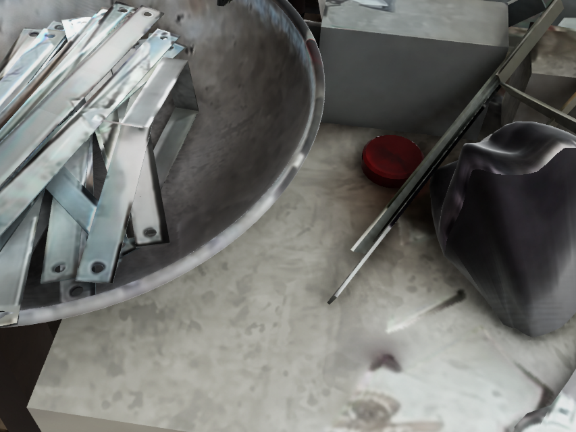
Prompt: Tell me how far it is between the steel bar located at [430, 175] and the black curved shell located at [575, 218]. Give it in centimeters. Roughly is fine. Answer in JSON.
Response: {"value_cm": 9}

Prompt: Could you estimate how far the steel bar located at [430, 175] is from the camera, in centimeters? Roughly is fine. Answer in JSON.
Response: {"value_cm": 42}

Prompt: Which of the point at [344, 114] and the black curved shell located at [575, 218] is at the greater distance from the camera? Answer in JSON.
Response: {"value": "point at [344, 114]"}

Prompt: In this picture, how far from the camera is the point at [159, 190], in centimeters? Roughly is fine. Answer in JSON.
Response: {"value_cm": 40}

Prompt: Is the distance from the camera to the point at [452, 133] greater than the distance to the point at [533, 287]? Answer in JSON.
Response: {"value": true}

Prompt: distance from camera to the point at [167, 349], in centimeters? Roughly is fine. Answer in JSON.
Response: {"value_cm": 39}

